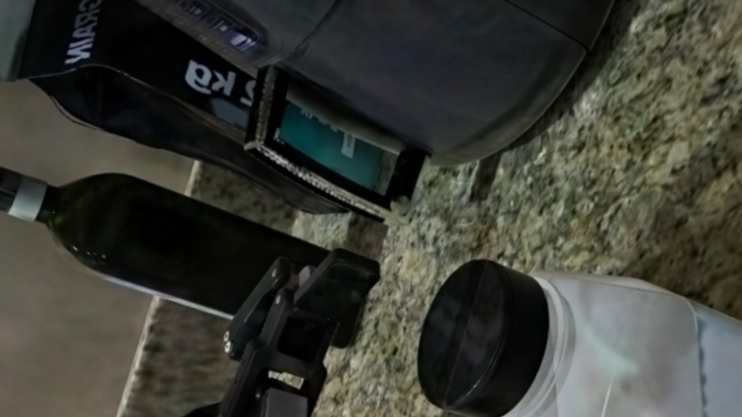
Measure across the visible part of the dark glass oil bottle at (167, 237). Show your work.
True span ≈ 7.7 cm
Endpoints: (148, 292), (183, 195)
Span in the image = sqrt((183 - 148)^2 + (292 - 195)^2) = 103 px
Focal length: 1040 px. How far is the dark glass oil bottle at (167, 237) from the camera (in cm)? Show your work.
Depth = focal length * true span / span in the image = 1040 * 7.7 / 103 = 77.7 cm
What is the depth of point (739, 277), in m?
0.504
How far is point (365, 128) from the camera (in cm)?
69.9
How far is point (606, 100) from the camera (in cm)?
64.6
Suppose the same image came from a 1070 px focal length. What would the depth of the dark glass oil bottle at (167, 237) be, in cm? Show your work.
Depth = focal length * true span / span in the image = 1070 * 7.7 / 103 = 80.0 cm
